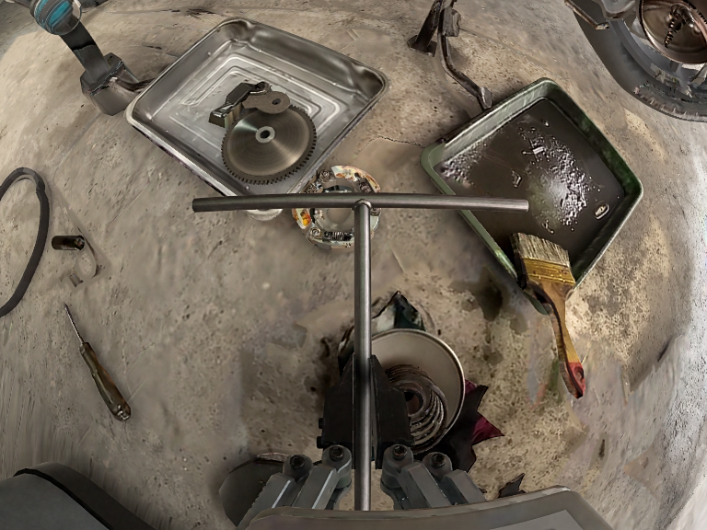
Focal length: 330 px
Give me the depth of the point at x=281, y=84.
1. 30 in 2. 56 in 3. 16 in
3.

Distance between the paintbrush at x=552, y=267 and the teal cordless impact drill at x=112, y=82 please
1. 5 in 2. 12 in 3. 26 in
3.

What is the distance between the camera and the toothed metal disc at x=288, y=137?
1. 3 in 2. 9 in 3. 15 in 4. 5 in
3.

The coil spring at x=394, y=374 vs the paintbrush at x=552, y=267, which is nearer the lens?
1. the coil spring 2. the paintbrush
1.

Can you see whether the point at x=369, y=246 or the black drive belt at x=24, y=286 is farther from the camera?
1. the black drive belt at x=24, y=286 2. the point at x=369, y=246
1.

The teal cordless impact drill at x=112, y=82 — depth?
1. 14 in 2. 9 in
1.

